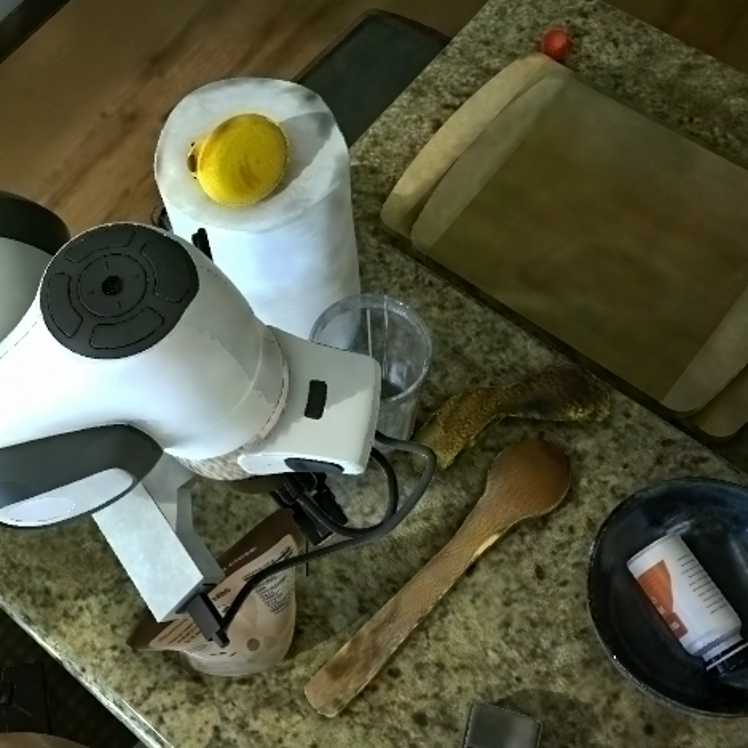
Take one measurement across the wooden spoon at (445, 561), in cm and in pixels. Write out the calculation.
Actual span ≈ 30.5 cm
Endpoints: (307, 700), (559, 448)
Span in the image = √((559 − 307)² + (700 − 448)²) = 356 px
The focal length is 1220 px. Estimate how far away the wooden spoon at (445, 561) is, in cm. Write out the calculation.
Depth = focal length × actual span ÷ span in the image = 1220 × 30.5 ÷ 356 = 104.5 cm
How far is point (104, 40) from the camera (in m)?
2.632
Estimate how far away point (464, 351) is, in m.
1.132
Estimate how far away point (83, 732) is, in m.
1.936
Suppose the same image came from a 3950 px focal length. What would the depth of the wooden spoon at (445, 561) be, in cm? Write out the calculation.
Depth = focal length × actual span ÷ span in the image = 3950 × 30.5 ÷ 356 = 338.4 cm
